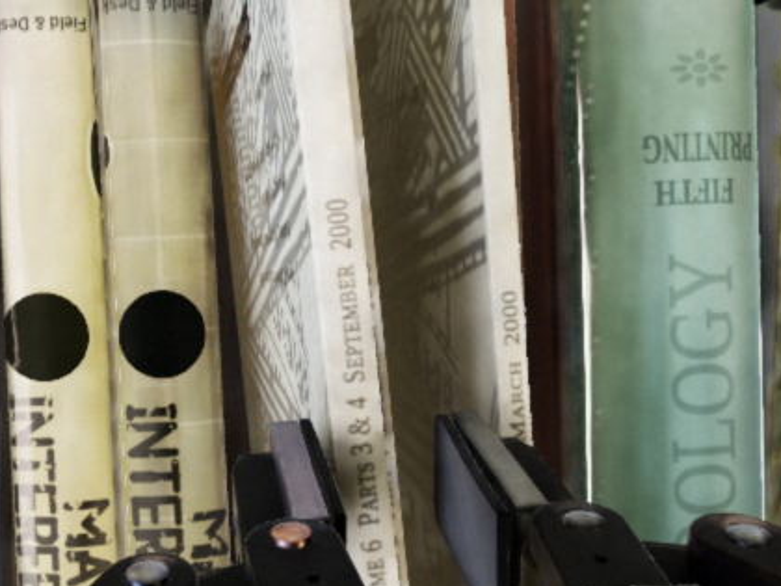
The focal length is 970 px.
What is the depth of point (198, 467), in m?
0.265
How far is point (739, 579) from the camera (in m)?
0.114
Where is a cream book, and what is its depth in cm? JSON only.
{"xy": [168, 345], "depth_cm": 26.1}
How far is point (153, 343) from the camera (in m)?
0.260
